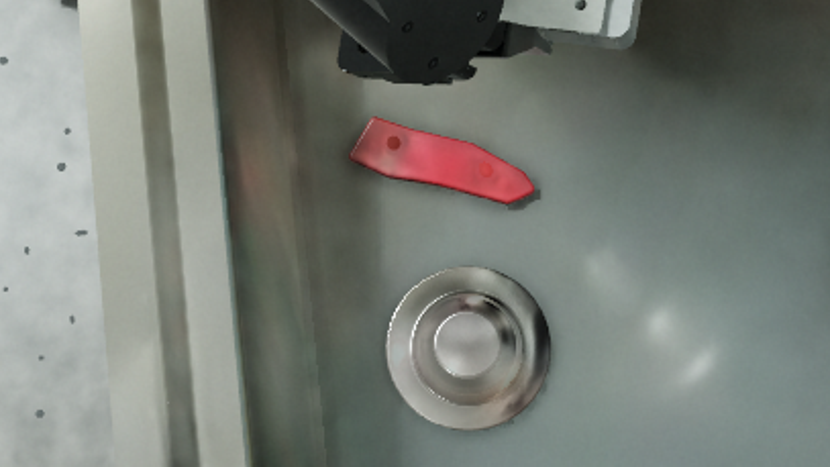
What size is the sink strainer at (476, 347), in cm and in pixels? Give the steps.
Physical size ≈ 8.6 cm
Opposite edges: (385, 347), (550, 347)
Apparent size = 550 - 385 = 165 px
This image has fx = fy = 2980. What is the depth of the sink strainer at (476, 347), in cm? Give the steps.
Depth = focal length · physical size / apparent size = 2980 · 8.6 / 165 = 155.3 cm
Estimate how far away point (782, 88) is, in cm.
158.2
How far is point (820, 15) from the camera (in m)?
1.59
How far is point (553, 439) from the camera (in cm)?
155.0
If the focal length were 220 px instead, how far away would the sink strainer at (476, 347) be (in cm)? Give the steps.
Depth = focal length · physical size / apparent size = 220 · 8.6 / 165 = 11.5 cm
